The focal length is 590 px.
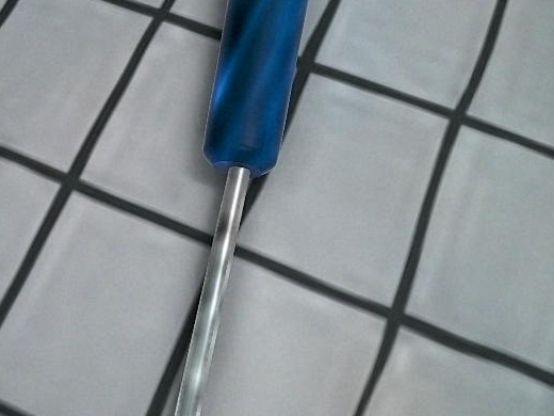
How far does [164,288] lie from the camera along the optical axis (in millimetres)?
127

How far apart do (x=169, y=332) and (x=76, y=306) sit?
0.069ft

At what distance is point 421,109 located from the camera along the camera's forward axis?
139mm

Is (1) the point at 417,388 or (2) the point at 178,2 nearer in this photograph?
(1) the point at 417,388

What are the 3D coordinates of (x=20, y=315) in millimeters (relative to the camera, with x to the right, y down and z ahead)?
(-55, 23, 126)

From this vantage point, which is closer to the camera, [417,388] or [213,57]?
[417,388]

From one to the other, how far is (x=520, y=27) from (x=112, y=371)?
12.3cm

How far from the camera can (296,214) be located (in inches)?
5.18

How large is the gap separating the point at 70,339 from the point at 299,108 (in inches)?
2.83

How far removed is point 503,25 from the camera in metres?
0.14

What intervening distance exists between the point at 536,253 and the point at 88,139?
0.10 m

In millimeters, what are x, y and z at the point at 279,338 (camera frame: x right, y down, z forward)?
(0, 27, 124)

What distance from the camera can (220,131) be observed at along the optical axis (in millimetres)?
121

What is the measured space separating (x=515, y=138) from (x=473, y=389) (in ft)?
0.18

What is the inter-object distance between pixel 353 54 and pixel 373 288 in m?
0.06

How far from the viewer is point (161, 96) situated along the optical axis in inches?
5.51

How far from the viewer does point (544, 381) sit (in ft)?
0.40

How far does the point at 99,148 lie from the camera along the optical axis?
0.14m

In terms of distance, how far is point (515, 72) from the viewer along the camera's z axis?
0.463ft

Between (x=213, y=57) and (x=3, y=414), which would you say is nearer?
(x=3, y=414)

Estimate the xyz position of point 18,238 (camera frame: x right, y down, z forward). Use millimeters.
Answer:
(-57, 7, 131)
